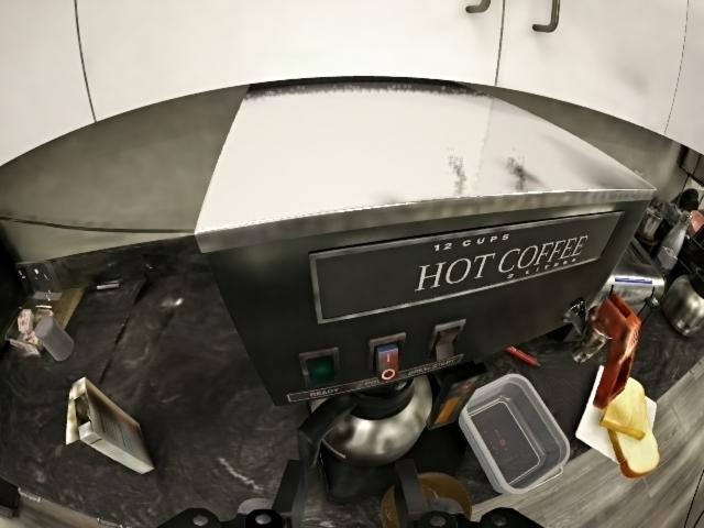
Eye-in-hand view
Prompt: the coffee maker located at (315,202) further than 5 inches from cam
True or false?
Response: False.

Prompt: What distance separates the coffee maker located at (315,202) from the clear food tub located at (496,422)? No need to be exact.
Response: About 20 inches, straight-line.

Prompt: Estimate how far from the lens point (530,216) is. No need to be exact.
Response: Around 4 inches.

Prompt: i need the depth for the clear food tub located at (496,422)
No need to be exact.
Response: That's 17 inches.

Prompt: Tell me the distance from the camera to point (127,67). No need to be exact.
Response: It's roughly 7 inches from the lens.

